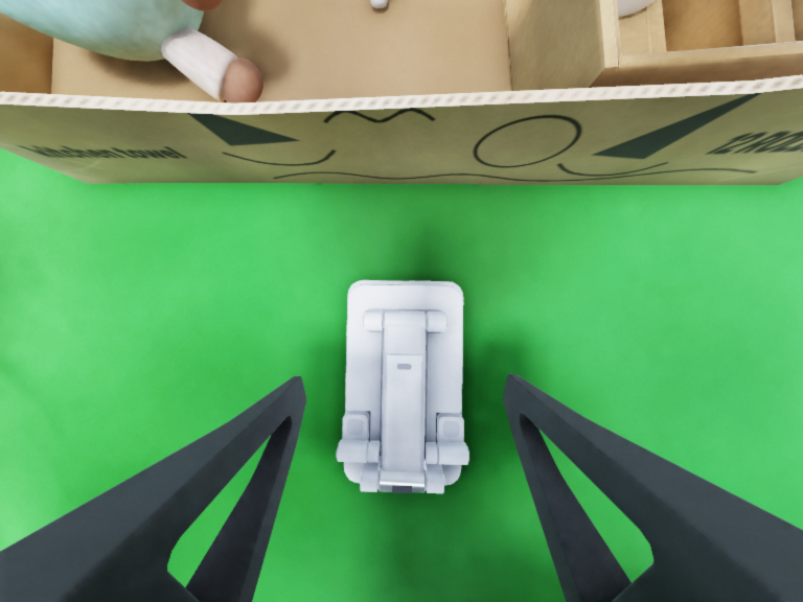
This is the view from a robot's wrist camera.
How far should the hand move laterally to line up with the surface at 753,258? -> 0.207 meters right
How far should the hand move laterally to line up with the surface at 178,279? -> 0.135 meters left
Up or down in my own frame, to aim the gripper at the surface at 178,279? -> up
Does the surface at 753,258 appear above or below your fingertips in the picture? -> above
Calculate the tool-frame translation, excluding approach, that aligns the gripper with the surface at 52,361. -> 0.213 meters left, 0.023 meters down
